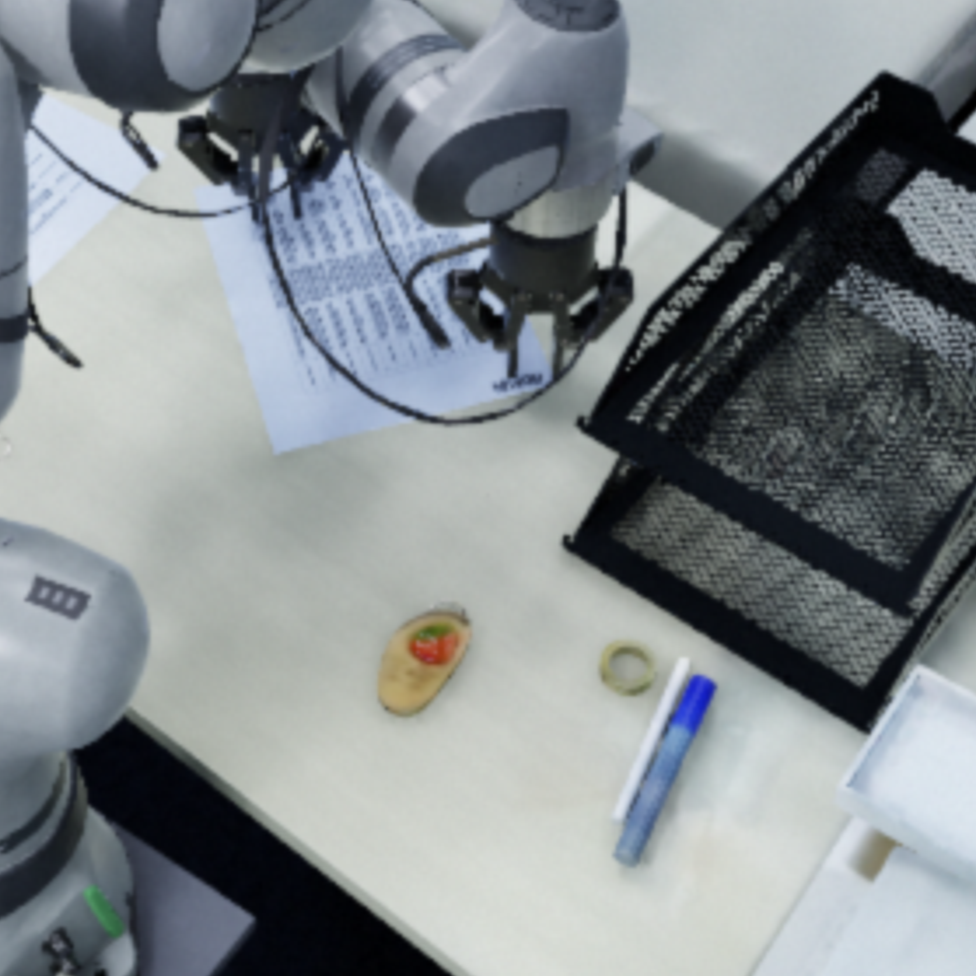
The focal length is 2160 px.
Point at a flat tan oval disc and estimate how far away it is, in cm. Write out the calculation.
Position in the image: (442, 641)
Edges: (392, 635), (450, 674)
Span in the image = √((450 − 392)² + (674 − 635)²) = 70 px
Real span ≈ 5.0 cm
Distance from the camera = focal length × real span / span in the image = 2160 × 5.0 / 70 = 154.3 cm
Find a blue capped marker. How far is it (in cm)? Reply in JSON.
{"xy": [659, 792], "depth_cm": 137.9}
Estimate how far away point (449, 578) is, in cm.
150.4
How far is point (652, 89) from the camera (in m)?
2.303
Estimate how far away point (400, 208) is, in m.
1.724
